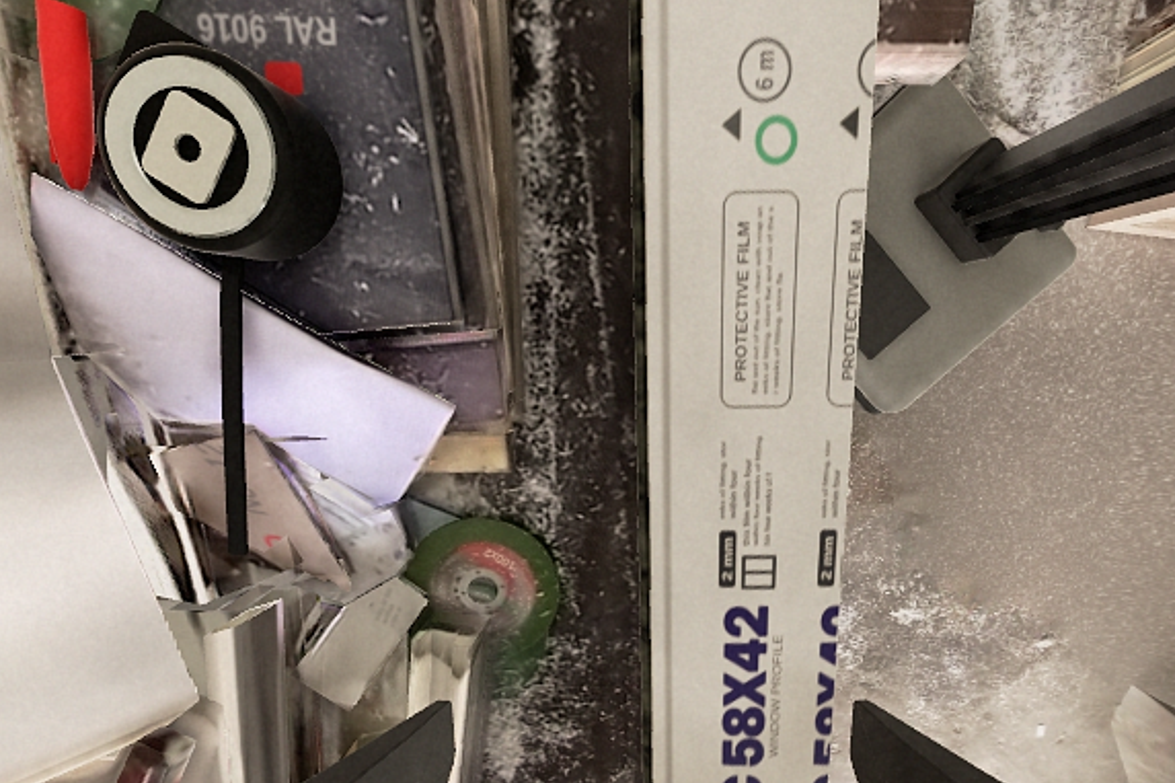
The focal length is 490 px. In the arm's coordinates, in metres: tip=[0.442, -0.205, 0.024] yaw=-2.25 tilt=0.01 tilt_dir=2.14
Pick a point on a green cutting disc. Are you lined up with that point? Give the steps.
Green cutting disc: at (428, 574)
Going straight down, the gripper lands at: (653, 612)
Offset right in the image ≈ -0.126 m
Offset up in the image ≈ -0.053 m (as if seen from straight overhead; perspective puts the point's pixel above the landing spot)
Image right, in the arm's axes = (cos(yaw), sin(yaw)) = (cos(-2.25), sin(-2.25)) = (-0.628, -0.778)
Image up, in the arm's axes = (-sin(yaw), cos(yaw)) = (0.778, -0.628)
Move = offset right × image right + offset up × image up = -0.126 × (-0.628, -0.778) + (-0.053) × (0.778, -0.628) = (0.038, 0.131) m
Target = tip + move = (0.442, -0.205) + (0.038, 0.131) = (0.480, -0.074) m
Distance to move = √(0.038² + 0.131²) = 0.136 m
Lined up (within 0.02 m)? 0.136 ≥ 0.02, so no
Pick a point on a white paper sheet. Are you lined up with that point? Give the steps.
White paper sheet: at (107, 255)
Going straight down, the gripper lands at: (653, 612)
Offset right in the image ≈ -0.186 m
Offset up in the image ≈ 0.106 m
Image right, in the arm's axes = (cos(yaw), sin(yaw)) = (cos(-2.25), sin(-2.25)) = (-0.628, -0.778)
Image up, in the arm's axes = (-sin(yaw), cos(yaw)) = (0.778, -0.628)
Move = offset right × image right + offset up × image up = -0.186 × (-0.628, -0.778) + 0.106 × (0.778, -0.628) = (0.199, 0.078) m
Target = tip + move = (0.442, -0.205) + (0.199, 0.078) = (0.641, -0.127) m
Distance to move = √(0.199² + 0.078²) = 0.214 m
Lined up (within 0.02 m)? 0.214 ≥ 0.02, so no
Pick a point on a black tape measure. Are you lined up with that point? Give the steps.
Black tape measure: at (274, 196)
Going straight down, the gripper lands at: (653, 612)
Offset right in the image ≈ -0.114 m
Offset up in the image ≈ 0.121 m
Image right, in the arm's axes = (cos(yaw), sin(yaw)) = (cos(-2.25), sin(-2.25)) = (-0.628, -0.778)
Image up, in the arm's axes = (-sin(yaw), cos(yaw)) = (0.778, -0.628)
Move = offset right × image right + offset up × image up = -0.114 × (-0.628, -0.778) + 0.121 × (0.778, -0.628) = (0.166, 0.013) m
Target = tip + move = (0.442, -0.205) + (0.166, 0.013) = (0.608, -0.192) m
Distance to move = √(0.166² + 0.013²) = 0.167 m
Lined up (within 0.02 m)? 0.167 ≥ 0.02, so no
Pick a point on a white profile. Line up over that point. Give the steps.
White profile: at (759, 436)
Going straight down, the gripper lands at: (653, 612)
Offset right in the image ≈ 0.029 m
Offset up in the image ≈ 0.053 m
Image right, in the arm's axes = (cos(yaw), sin(yaw)) = (cos(-2.25), sin(-2.25)) = (-0.628, -0.778)
Image up, in the arm's axes = (-sin(yaw), cos(yaw)) = (0.778, -0.628)
Move = offset right × image right + offset up × image up = 0.029 × (-0.628, -0.778) + 0.053 × (0.778, -0.628) = (0.023, -0.056) m
Target = tip + move = (0.442, -0.205) + (0.023, -0.056) = (0.465, -0.261) m
Distance to move = √(0.023² + (-0.056)²) = 0.061 m
Lined up to begin with (within 0.02 m)? 0.061 ≥ 0.02, so no
